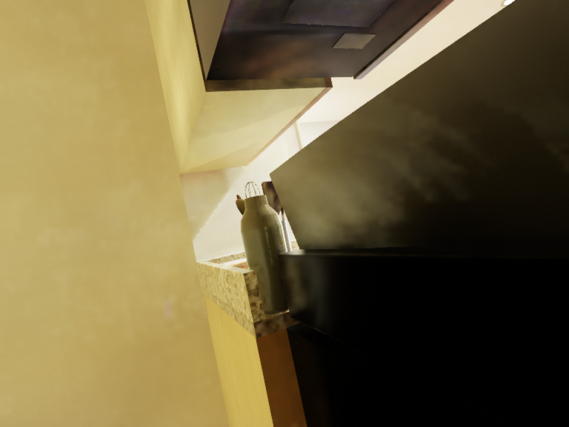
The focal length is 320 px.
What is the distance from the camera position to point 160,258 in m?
1.309

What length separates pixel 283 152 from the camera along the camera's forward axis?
1.574 m

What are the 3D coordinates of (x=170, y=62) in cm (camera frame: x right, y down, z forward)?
(-36.0, -47.6, 100.6)

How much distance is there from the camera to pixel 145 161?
1329 mm

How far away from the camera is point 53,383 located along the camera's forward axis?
1130 mm

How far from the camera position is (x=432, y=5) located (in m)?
0.552

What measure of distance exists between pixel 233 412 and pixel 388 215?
3.492 ft

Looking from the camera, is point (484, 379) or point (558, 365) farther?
point (484, 379)

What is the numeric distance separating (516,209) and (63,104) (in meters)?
1.497

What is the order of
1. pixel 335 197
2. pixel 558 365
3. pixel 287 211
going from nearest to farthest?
pixel 558 365, pixel 335 197, pixel 287 211

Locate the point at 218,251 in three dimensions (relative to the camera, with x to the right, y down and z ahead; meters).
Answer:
(-0.292, 0.168, 1.401)

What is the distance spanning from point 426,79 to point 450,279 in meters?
0.171

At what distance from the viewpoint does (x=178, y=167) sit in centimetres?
130.8

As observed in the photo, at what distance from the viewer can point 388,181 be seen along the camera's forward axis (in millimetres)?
362

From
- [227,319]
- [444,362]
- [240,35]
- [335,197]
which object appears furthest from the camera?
[227,319]

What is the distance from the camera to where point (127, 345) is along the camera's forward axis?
48.41 inches

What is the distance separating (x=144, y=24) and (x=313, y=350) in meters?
1.505

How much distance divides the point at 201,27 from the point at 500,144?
557 mm

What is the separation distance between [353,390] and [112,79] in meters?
1.431

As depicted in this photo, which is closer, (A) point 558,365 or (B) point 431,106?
(A) point 558,365

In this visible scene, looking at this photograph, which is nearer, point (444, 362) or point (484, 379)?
point (484, 379)

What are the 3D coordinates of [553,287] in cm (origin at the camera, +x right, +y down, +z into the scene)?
(16.8, 4.6, 20.4)

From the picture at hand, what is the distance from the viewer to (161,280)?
130.2 cm
